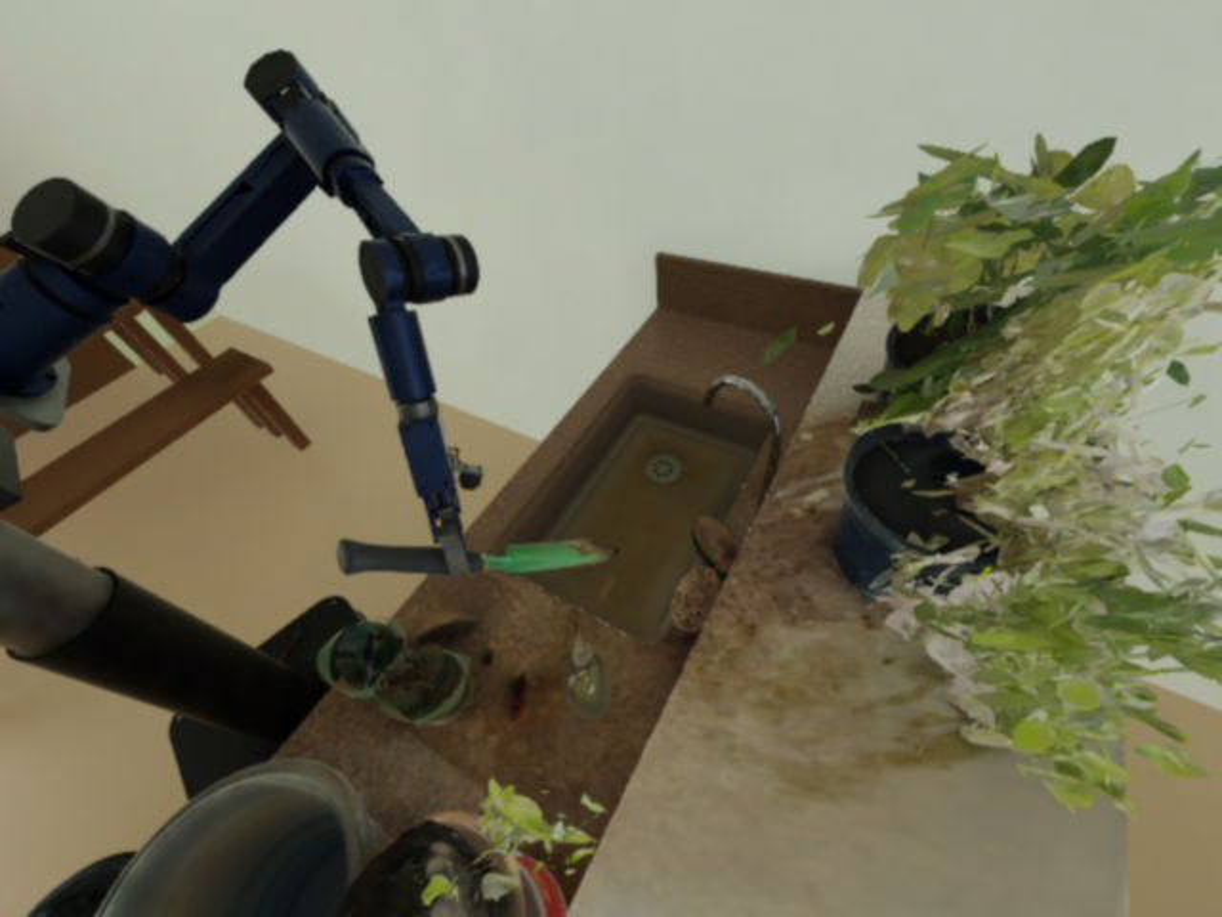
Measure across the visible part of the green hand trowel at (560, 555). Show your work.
Real size ≈ 20.2 cm
Opposite edges: (467, 563), (621, 550)
Apparent size = sqrt((621 - 467)^2 + (563 - 550)^2) = 155 px
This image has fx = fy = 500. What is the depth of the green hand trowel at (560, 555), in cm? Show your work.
Depth = focal length * real size / apparent size = 500 * 20.2 / 155 = 65.2 cm
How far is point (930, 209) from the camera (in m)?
0.537
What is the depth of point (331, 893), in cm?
61.4
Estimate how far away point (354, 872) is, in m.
0.449
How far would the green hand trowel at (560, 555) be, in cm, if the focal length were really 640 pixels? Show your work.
Depth = focal length * real size / apparent size = 640 * 20.2 / 155 = 83.4 cm
